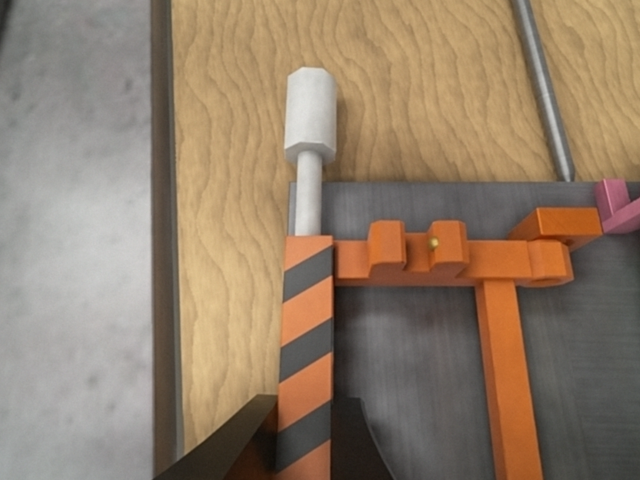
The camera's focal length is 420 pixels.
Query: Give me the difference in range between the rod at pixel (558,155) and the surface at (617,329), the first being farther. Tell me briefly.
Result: 2.1 centimeters.
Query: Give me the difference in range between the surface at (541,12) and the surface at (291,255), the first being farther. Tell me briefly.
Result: 6.0 centimeters.
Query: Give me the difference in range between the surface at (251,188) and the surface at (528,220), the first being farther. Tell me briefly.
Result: 3.1 centimeters.
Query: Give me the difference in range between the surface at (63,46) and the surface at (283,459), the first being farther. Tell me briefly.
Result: 6.6 centimeters.
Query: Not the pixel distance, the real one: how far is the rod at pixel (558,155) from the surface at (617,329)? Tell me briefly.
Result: It comes to 5.8 centimeters.
